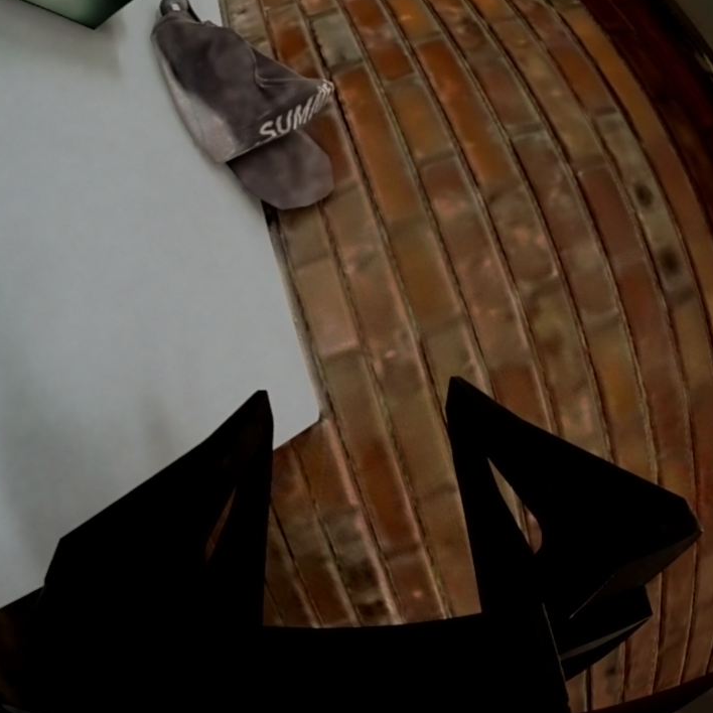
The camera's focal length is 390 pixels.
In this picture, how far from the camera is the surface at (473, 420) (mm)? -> 91 millimetres
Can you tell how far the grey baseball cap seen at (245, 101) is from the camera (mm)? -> 288 millimetres
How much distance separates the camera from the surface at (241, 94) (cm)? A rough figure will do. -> 28 centimetres
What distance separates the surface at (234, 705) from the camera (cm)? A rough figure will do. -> 3 centimetres
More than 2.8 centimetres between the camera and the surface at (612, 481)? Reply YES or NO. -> YES
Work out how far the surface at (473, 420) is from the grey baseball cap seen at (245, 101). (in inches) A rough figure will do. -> 13 inches
